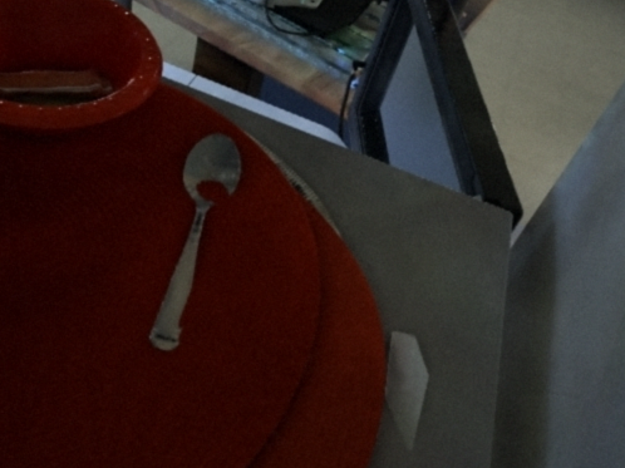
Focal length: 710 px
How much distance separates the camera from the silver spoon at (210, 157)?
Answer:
around 48.7 cm
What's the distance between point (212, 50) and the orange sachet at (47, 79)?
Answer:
around 73.5 cm
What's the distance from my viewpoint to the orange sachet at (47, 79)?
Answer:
around 49.6 cm
